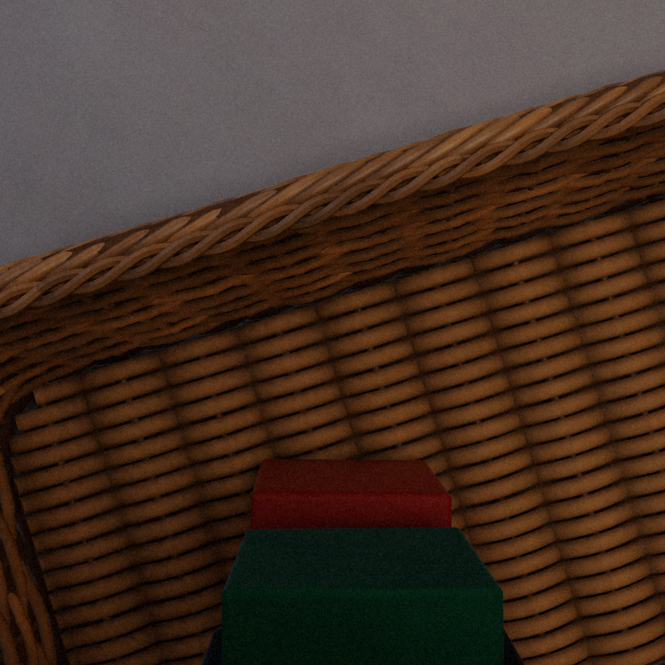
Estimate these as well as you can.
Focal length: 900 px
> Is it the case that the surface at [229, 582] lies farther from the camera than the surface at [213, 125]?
no
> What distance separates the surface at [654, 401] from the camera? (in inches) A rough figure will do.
11 inches
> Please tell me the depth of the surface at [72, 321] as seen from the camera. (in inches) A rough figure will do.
10 inches
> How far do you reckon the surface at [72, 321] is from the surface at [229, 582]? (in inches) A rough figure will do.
4 inches
